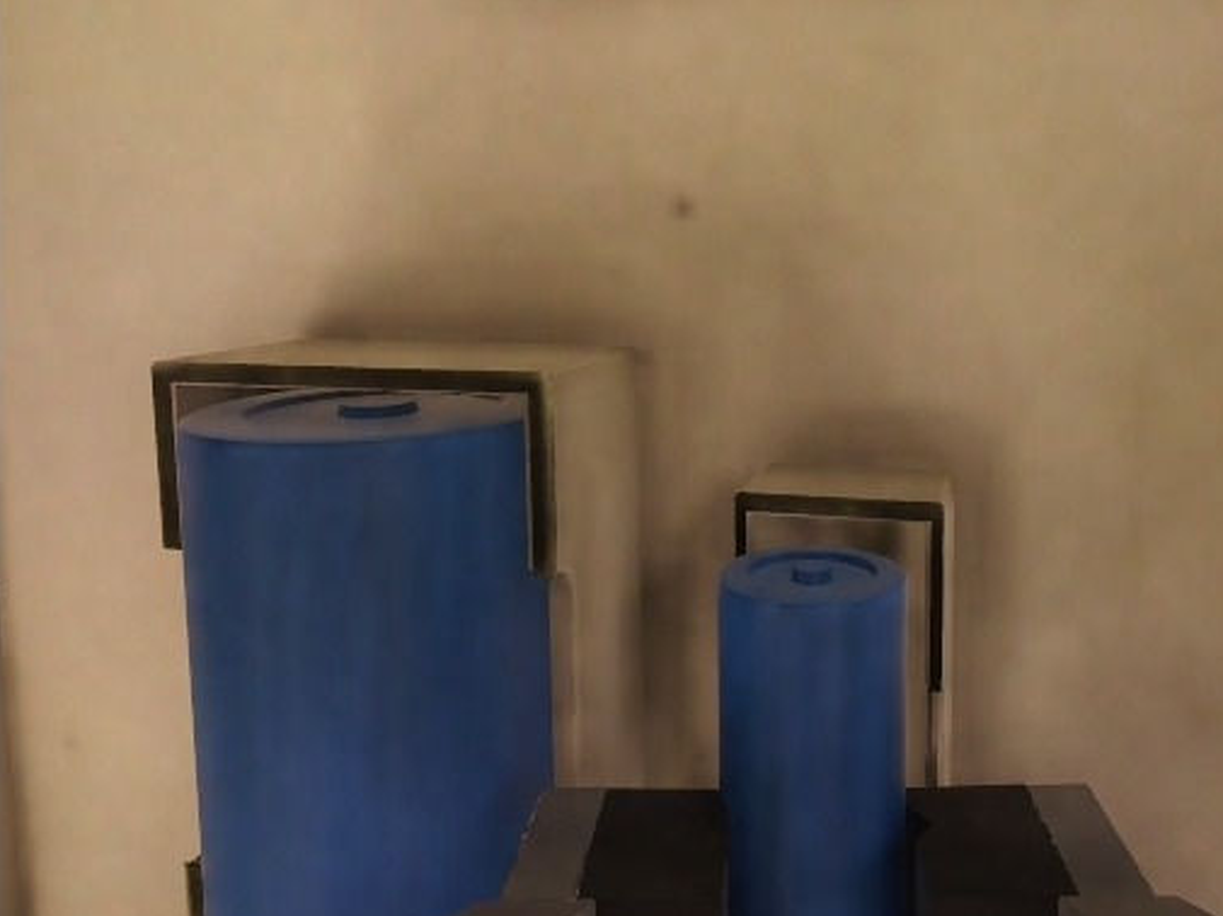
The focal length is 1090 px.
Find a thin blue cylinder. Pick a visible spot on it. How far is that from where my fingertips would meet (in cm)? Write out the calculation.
Where the fingertips would meet: pixel (813, 861), depth ≈ 8.9 cm
Thin blue cylinder: pixel (846, 808), depth ≈ 7.7 cm
Ahead = object depth − fingertip depth = 7.7 − 8.9 = -1.2 cm
Right of the fingertips ≈ 0.2 cm
Down from the fingertips ≈ -0.9 cm
Total distance = √(ahead² + right² + down²) = √((-1.2)² + 0.2² + (-0.9)²) = 1.5 cm
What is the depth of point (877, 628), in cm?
7.7
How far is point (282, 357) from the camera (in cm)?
10.1
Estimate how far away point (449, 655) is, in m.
0.09
